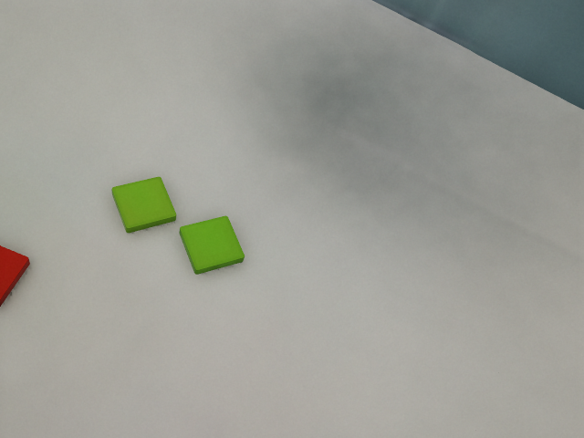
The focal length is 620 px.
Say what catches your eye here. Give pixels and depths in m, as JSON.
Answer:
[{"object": "green tile", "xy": [130, 199], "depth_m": 0.310}]

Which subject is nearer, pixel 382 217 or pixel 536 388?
pixel 536 388

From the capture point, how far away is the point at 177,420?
0.26 m

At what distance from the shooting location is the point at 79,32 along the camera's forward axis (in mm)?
371

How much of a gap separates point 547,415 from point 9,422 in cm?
24.4

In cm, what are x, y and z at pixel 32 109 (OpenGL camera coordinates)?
(-13.9, 5.9, -33.3)

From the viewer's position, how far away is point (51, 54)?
0.36 metres

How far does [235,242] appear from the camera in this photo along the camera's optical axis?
1.017 ft

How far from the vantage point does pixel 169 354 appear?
10.94 inches

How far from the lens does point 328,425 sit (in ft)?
0.91

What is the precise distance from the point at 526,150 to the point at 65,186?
0.920 ft

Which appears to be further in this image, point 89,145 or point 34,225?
point 89,145

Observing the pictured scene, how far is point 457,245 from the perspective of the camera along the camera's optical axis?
34.6 cm

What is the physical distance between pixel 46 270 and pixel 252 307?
9.7 centimetres

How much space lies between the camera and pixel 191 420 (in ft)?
0.87

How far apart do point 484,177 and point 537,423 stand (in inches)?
5.81

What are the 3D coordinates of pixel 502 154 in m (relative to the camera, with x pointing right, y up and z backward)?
(0.133, 0.041, -0.393)

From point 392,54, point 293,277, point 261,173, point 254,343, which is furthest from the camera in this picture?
point 392,54
